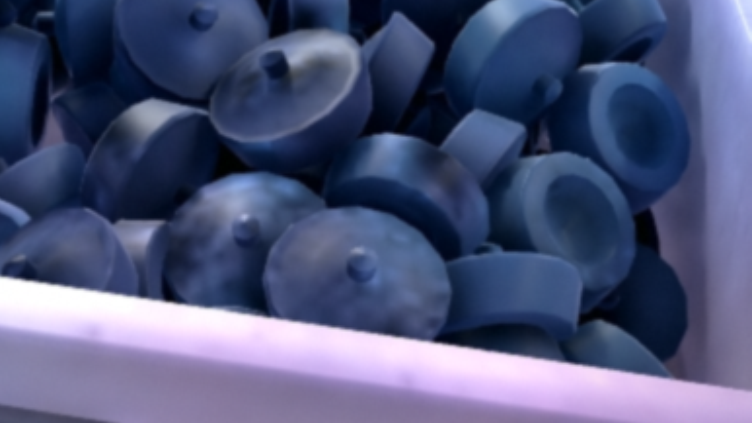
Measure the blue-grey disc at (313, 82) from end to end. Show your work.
True span ≈ 2.8 cm
Opposite edges: (238, 157), (355, 41)
Span in the image = √((355 − 238)² + (157 − 41)²) = 165 px
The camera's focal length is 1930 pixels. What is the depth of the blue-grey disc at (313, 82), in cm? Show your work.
Depth = focal length × true span / span in the image = 1930 × 2.8 / 165 = 32.8 cm
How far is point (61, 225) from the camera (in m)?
0.299
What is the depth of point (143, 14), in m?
0.337
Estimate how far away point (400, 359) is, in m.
0.244
